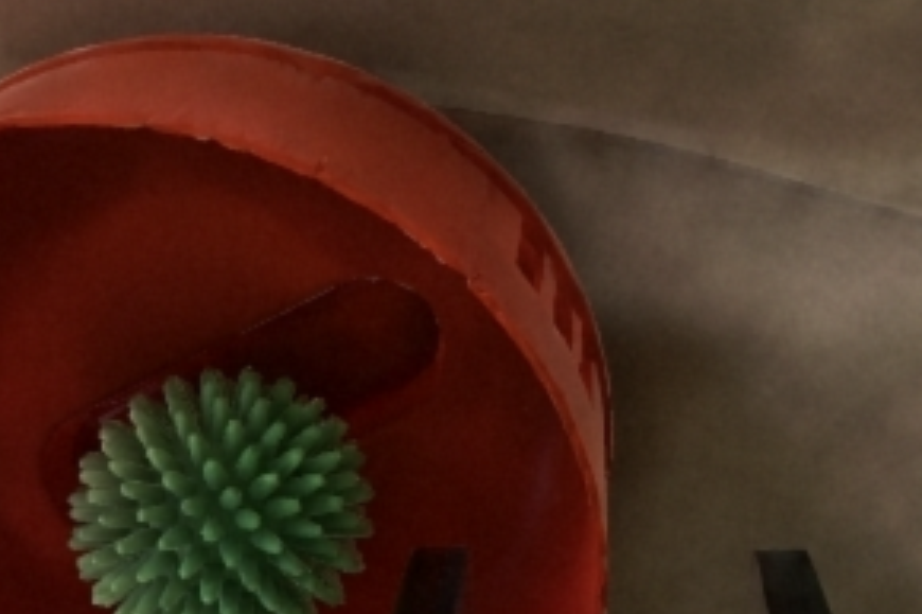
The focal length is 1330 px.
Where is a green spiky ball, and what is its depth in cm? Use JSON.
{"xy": [249, 466], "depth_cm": 18.6}
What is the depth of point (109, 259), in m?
0.208
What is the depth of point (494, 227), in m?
0.178
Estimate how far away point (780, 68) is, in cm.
20.6
